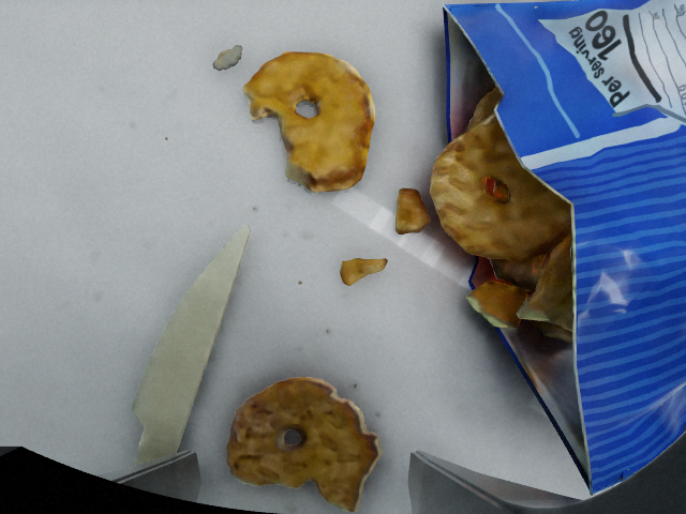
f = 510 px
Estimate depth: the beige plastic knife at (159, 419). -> 0.142 m
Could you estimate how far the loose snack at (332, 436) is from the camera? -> 0.141 m
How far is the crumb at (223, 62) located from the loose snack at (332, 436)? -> 0.113 m
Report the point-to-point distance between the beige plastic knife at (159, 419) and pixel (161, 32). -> 0.114 m
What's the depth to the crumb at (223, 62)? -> 0.148 m
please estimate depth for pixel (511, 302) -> 0.139 m
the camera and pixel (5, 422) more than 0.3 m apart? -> No
